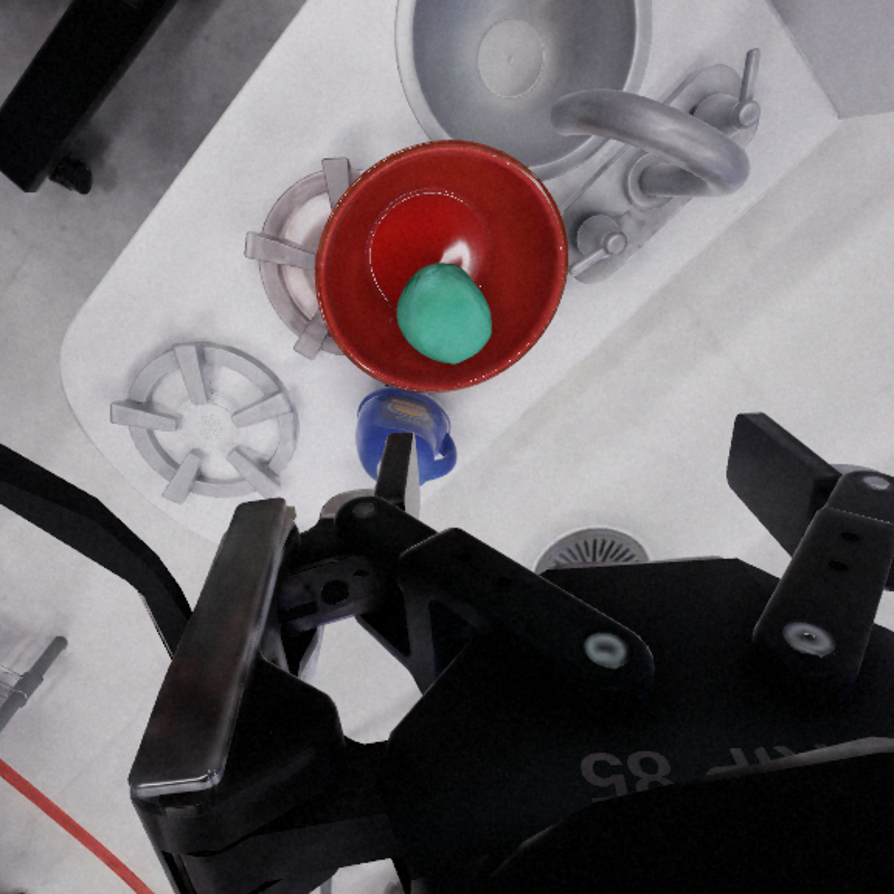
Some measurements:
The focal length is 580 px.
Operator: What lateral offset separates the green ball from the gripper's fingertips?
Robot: 4.9 cm to the left
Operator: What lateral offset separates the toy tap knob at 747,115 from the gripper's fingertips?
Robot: 13.9 cm to the right
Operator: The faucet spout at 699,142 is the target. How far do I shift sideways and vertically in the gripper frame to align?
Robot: 7.5 cm to the right, 8.1 cm up
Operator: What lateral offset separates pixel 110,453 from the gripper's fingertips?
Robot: 31.3 cm to the left
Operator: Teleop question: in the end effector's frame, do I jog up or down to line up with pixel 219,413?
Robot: down
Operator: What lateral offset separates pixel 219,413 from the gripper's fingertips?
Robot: 21.3 cm to the left
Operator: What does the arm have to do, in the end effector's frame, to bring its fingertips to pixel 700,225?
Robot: 15.0 cm to the right, 3.2 cm up, 29.3 cm forward
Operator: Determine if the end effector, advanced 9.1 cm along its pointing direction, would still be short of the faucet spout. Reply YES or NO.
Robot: YES
